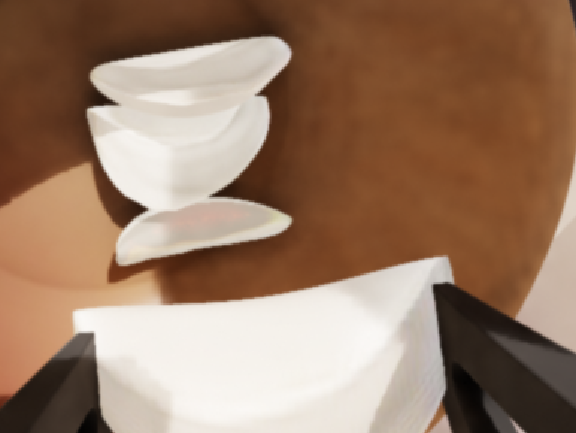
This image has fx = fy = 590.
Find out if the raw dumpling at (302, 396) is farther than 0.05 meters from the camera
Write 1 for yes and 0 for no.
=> 1
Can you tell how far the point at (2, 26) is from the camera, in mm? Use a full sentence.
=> In this image, the depth of the point at (2, 26) is roughly 160 millimeters.
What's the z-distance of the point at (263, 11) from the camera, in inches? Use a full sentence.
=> The z-distance from the camera to the point at (263, 11) is 7.8 inches.
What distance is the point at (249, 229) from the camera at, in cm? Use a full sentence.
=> Relative to the camera, the point at (249, 229) sits at a depth of 21.6 centimeters.
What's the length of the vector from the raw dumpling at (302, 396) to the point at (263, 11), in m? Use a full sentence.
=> The vector from the raw dumpling at (302, 396) to the point at (263, 11) has a length of 0.135 meters.
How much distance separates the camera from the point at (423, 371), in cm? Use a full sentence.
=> The point at (423, 371) is at a depth of 11.0 centimeters.
